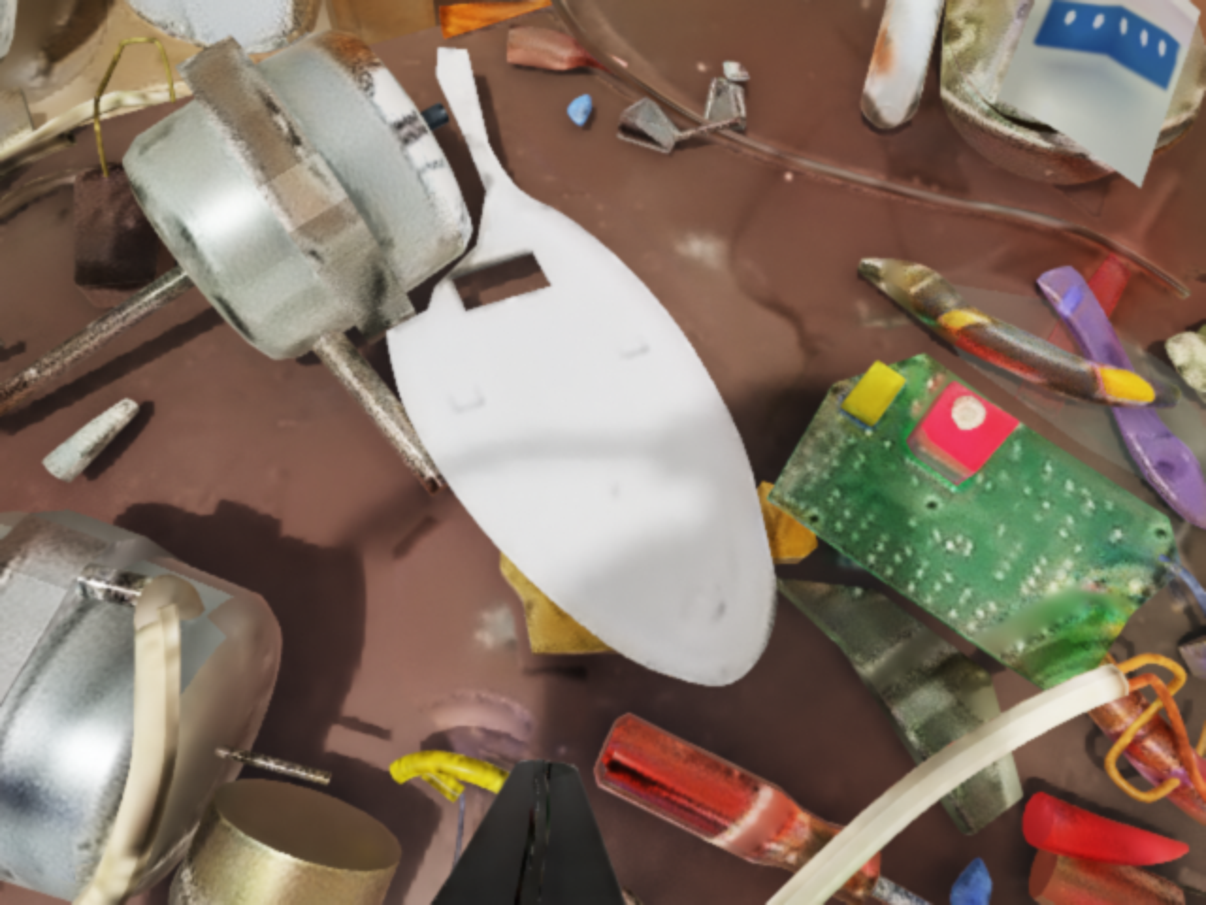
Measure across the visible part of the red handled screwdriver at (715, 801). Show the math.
True size ≈ 2.2 cm
Opposite edges: (698, 836), (734, 764)
Size in pixels = √((734 - 698)² + (836 - 764)²) = 80 px
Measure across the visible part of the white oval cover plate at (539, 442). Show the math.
True size ≈ 9.4 cm
Opposite edges: (442, 476), (663, 307)
Size in pixels = √((663 - 442)² + (476 - 307)²) = 278 px
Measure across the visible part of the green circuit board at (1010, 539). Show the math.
True size ≈ 11.5 cm
Opposite edges: (817, 409), (1128, 619)
Size in pixels = √((1128 - 817)² + (619 - 409)²) = 375 px
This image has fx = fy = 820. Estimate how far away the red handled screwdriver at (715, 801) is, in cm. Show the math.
Distance = focal length · true size / size in pixels = 820 · 2.2 / 80 = 22.6 cm
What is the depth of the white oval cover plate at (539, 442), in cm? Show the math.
Distance = focal length · true size / size in pixels = 820 · 9.4 / 278 = 27.7 cm
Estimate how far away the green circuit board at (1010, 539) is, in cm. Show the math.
Distance = focal length · true size / size in pixels = 820 · 11.5 / 375 = 25.1 cm
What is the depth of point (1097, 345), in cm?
31.4
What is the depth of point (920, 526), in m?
0.262
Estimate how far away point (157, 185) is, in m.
0.229
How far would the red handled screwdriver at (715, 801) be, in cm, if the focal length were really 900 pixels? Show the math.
Distance = focal length · true size / size in pixels = 900 · 2.2 / 80 = 24.8 cm
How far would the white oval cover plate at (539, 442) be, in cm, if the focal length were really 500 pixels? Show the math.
Distance = focal length · true size / size in pixels = 500 · 9.4 / 278 = 16.9 cm
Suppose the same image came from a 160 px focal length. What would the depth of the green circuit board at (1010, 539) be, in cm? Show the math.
Distance = focal length · true size / size in pixels = 160 · 11.5 / 375 = 4.9 cm
